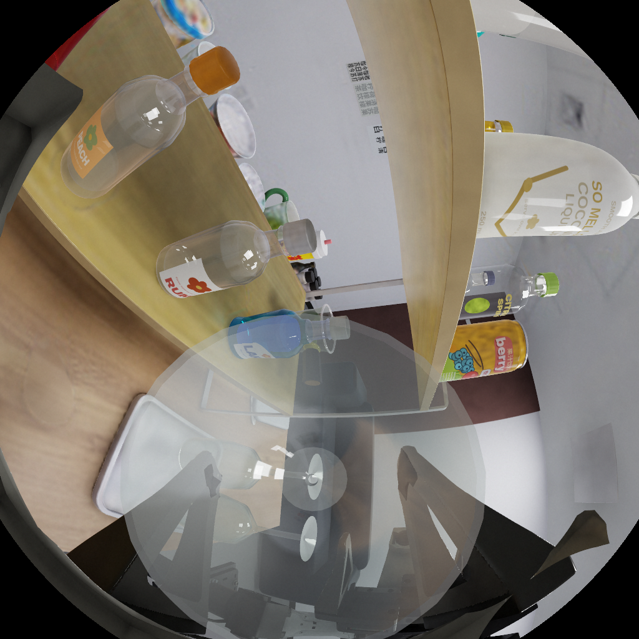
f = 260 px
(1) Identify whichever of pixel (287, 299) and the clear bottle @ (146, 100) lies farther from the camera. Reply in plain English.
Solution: Pixel (287, 299) is further away.
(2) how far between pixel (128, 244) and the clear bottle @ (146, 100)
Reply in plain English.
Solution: Estimated: 9.0 cm.
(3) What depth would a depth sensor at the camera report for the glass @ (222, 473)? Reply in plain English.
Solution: Depth: 8.7 cm.
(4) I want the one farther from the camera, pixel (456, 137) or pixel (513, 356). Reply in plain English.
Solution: Farther: pixel (513, 356)
